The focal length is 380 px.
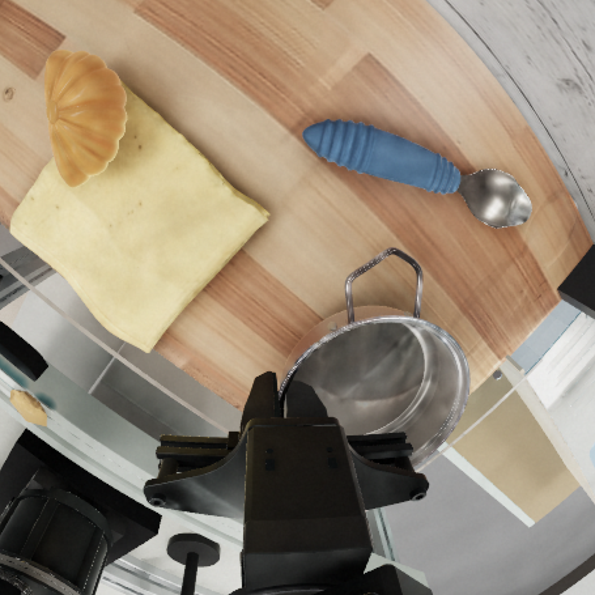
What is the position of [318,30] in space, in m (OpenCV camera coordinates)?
(0.013, -0.130, 0.154)

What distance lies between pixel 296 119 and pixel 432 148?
0.234ft

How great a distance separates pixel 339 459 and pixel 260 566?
3.5 cm

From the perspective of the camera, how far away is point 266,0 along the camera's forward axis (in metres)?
0.146

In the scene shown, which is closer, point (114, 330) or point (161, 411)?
point (114, 330)

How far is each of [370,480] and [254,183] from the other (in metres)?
0.140

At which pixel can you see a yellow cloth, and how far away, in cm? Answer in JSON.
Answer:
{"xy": [102, 237], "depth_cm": 17.4}

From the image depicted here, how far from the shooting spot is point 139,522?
256mm

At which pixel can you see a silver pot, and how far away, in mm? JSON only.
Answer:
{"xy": [357, 364], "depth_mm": 192}

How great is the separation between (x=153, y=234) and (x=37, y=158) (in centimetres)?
8.2

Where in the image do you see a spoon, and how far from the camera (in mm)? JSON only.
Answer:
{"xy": [370, 153], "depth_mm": 162}

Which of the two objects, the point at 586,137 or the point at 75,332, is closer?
the point at 586,137

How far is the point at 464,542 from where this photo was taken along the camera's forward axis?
3.827 feet

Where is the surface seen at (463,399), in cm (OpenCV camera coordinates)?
(8.5, 5.1, 17.6)

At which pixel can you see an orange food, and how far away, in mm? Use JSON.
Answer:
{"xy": [96, 96], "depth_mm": 115}

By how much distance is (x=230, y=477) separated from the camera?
0.362ft

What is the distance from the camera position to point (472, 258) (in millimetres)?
202

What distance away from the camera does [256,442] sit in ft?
0.319

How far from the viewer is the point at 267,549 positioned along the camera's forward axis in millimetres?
65

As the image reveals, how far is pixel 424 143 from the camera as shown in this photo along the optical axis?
0.584ft

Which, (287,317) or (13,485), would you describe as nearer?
(287,317)
